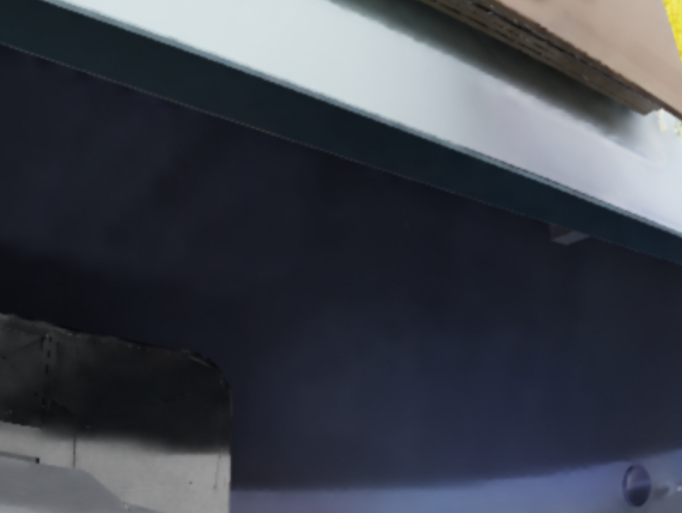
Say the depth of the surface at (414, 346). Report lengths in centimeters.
103.6cm
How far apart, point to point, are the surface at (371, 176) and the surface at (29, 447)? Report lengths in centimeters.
76.2cm
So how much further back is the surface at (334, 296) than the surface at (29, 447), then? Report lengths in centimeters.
49.4cm
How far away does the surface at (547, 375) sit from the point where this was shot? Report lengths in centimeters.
118.6cm
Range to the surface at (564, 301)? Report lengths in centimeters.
127.5cm
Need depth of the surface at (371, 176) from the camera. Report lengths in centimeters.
108.4cm
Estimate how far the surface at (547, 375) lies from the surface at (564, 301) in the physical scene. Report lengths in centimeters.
18.7cm
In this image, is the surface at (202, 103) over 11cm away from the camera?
yes
